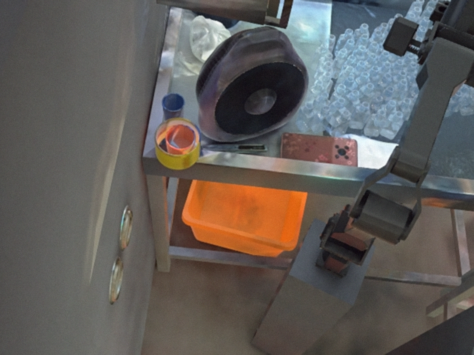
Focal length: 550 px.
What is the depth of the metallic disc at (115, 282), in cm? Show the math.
Actual span ~ 8.2 cm
Opposite edges: (113, 303), (119, 257)
Span in pixels = sqrt((119 - 113)**2 + (303 - 257)**2) = 46 px
Depth = focal length * actual span / span in pixels = 550 * 8.2 / 46 = 98.0 cm
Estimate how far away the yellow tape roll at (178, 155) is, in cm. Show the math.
Actual span ~ 10.7 cm
Opposite edges: (177, 117), (177, 169)
Span in pixels = 169 - 117 = 52 px
Depth = focal length * actual span / span in pixels = 550 * 10.7 / 52 = 113.2 cm
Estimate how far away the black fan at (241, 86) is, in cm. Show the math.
Actual span ~ 22.7 cm
Opposite edges: (197, 104), (303, 62)
Span in pixels = sqrt((303 - 197)**2 + (104 - 62)**2) = 114 px
Depth = focal length * actual span / span in pixels = 550 * 22.7 / 114 = 109.5 cm
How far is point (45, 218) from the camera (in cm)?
52.9
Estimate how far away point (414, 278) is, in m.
1.701
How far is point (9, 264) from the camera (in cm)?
44.7
